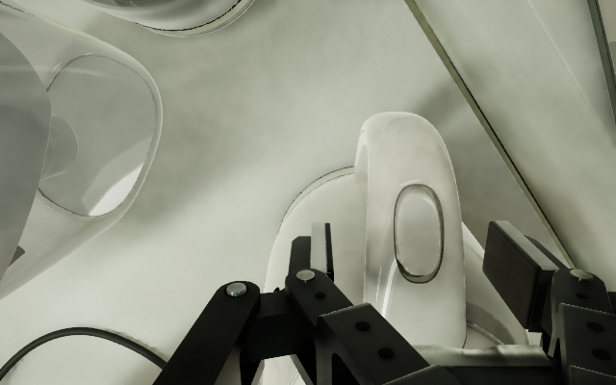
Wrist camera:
**Find: distance between gripper tips and the surface at (507, 193). [cm] Format: JSON**
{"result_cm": 24.5}

**What planar nudge makes the fingers point straight at the surface at (86, 363) in cm? Format: JSON Count left and up as positive.**
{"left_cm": 26.4, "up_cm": -22.9}

**How far back from the lens is the surface at (114, 333) in cm? Format: JSON**
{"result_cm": 41.3}

